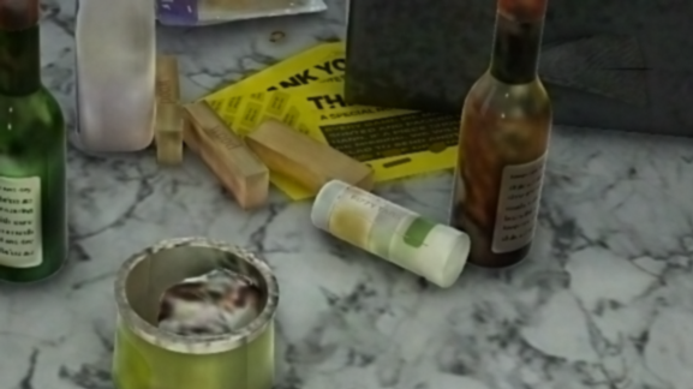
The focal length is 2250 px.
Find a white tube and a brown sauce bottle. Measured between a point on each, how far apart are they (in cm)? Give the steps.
White tube: pixel (360, 228), depth ≈ 124.3 cm
Brown sauce bottle: pixel (497, 132), depth ≈ 119.5 cm
Offset across the image ≈ 8.8 cm
Depth offset = 124.3 − 119.5 = 4.8 cm
Distance = √(offset across the image² + depth offset²) = √(8.8² + 4.8²) = 10.0 cm
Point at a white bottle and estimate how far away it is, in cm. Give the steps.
Position in the image: (115, 55)
Opposite edges: (75, 75), (154, 75)
Apparent size = 154 − 75 = 79 px
Real size ≈ 4.4 cm
Depth = focal length × real size ÷ apparent size = 2250 × 4.4 ÷ 79 = 125.3 cm
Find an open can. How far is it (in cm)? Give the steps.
Position in the image: (209, 357)
Opposite edges: (116, 331), (273, 336)
Apparent size = √((273 − 116)² + (336 − 331)²) = 157 px
Real size ≈ 7.9 cm
Depth = focal length × real size ÷ apparent size = 2250 × 7.9 ÷ 157 = 113.2 cm
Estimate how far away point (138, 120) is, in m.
1.290
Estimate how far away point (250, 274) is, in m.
1.156
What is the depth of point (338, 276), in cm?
124.4
